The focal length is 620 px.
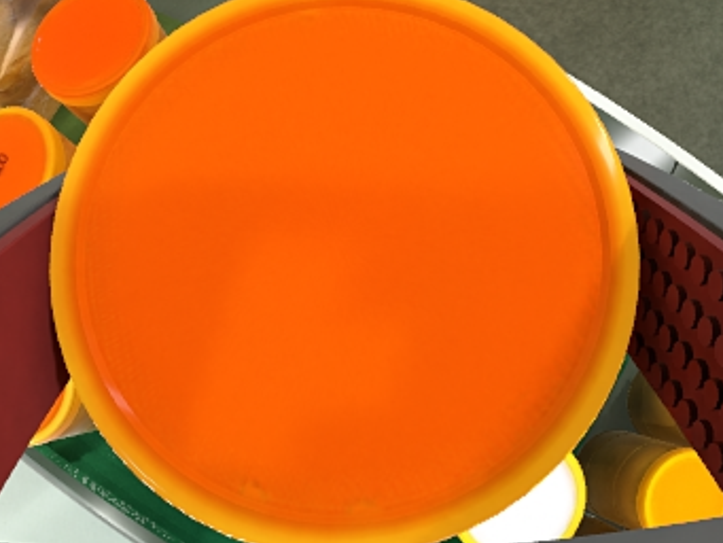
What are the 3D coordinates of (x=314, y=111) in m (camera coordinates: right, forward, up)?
(-0.006, 0.074, 0.019)

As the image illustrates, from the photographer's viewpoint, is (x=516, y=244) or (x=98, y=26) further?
(x=98, y=26)

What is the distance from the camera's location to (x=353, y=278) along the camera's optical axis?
7.0 centimetres

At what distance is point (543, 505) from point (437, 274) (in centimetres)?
24.9

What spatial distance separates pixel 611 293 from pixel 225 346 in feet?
0.149

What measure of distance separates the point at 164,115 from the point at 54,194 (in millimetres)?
20

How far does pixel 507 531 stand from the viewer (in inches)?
10.89

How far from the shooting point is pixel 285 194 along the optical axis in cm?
7.2

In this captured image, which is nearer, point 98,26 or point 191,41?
point 191,41

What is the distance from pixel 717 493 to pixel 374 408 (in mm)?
327

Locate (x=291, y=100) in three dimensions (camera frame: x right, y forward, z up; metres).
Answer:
(-0.009, 0.074, 0.021)

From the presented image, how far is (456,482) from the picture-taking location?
6.7 cm

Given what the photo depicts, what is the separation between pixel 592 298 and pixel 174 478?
53mm

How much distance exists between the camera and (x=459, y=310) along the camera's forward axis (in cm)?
7.0

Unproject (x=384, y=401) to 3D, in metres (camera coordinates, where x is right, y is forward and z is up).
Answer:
(0.003, 0.068, -0.014)

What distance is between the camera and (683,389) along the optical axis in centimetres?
6.2

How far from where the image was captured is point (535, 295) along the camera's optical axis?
0.070 metres

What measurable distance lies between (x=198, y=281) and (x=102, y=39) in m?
0.301

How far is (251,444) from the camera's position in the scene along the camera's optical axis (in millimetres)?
68

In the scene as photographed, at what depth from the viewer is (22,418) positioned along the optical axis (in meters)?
0.063

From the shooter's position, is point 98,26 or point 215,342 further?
point 98,26
